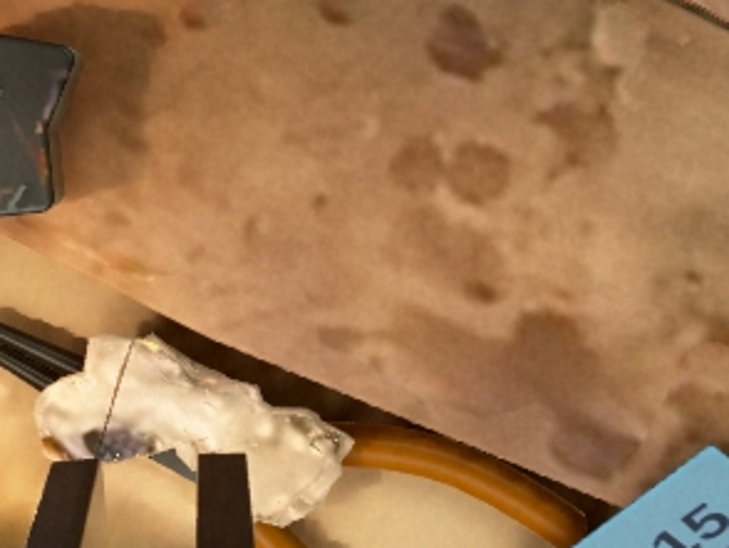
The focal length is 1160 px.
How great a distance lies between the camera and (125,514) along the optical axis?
0.286 metres

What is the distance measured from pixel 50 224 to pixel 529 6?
0.374 feet

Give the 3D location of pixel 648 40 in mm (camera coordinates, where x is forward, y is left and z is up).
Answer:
(261, -61, 51)

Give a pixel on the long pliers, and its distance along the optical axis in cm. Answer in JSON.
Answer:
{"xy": [559, 517], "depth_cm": 28.9}

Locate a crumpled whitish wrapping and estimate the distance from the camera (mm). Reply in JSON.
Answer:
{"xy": [97, 417], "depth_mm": 264}

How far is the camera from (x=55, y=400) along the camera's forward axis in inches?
10.45

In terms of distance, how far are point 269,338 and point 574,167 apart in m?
0.077

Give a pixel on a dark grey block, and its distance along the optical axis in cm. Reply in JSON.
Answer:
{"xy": [1, 162], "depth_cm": 22.5}

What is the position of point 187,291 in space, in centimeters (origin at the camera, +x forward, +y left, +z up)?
(25.4, 3.9, -0.4)

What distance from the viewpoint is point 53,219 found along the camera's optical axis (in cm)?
24.8

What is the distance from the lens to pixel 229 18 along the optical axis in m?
0.247

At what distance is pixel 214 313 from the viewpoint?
0.256 metres

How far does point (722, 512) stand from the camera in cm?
27.1

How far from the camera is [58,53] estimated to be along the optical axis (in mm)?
224

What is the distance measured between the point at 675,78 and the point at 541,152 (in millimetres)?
33

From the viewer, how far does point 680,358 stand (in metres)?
0.271

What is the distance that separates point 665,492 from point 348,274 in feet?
0.279
